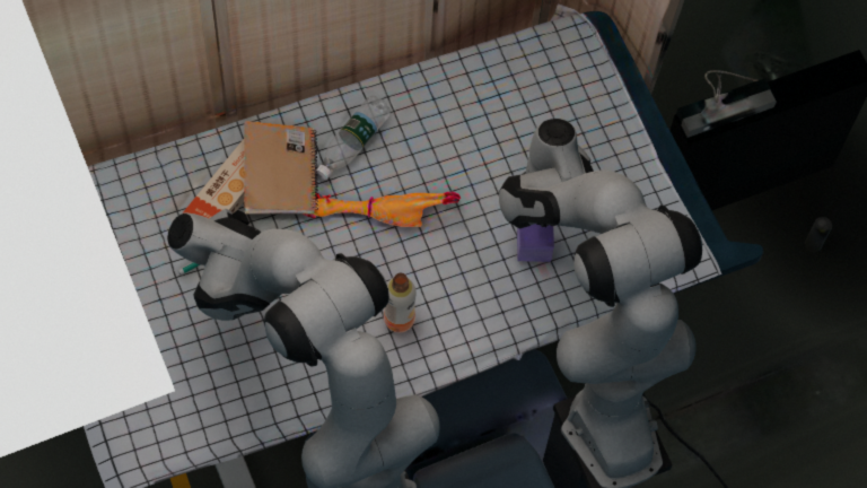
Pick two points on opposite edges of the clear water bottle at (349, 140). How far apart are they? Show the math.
Real size ≈ 19.9 cm
Edge pixels: (327, 168), (383, 100)
Apparent size = √((383 - 327)² + (168 - 100)²) = 88 px
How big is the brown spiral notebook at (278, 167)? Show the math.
Real size ≈ 15.6 cm
Edge pixels: (243, 167), (317, 167)
Apparent size = 317 - 243 = 74 px
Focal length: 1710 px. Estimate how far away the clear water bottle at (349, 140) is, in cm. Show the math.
Depth = focal length · real size / apparent size = 1710 · 19.9 / 88 = 386.7 cm
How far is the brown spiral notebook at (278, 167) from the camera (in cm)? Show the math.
Depth = focal length · real size / apparent size = 1710 · 15.6 / 74 = 360.5 cm
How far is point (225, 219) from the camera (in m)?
3.186
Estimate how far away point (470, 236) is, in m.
3.647
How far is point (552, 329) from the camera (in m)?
3.555
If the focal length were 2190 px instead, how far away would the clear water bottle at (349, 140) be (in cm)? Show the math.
Depth = focal length · real size / apparent size = 2190 · 19.9 / 88 = 495.2 cm
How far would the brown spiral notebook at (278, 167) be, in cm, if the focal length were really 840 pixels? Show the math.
Depth = focal length · real size / apparent size = 840 · 15.6 / 74 = 177.1 cm
